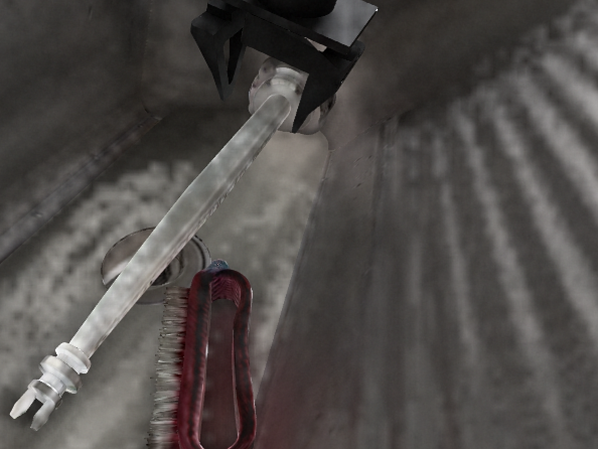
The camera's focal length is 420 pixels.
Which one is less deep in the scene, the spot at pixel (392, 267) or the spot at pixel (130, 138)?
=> The spot at pixel (392, 267).
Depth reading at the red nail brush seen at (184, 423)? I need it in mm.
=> 174 millimeters.
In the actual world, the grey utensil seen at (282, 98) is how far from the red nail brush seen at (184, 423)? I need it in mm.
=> 276 millimeters.
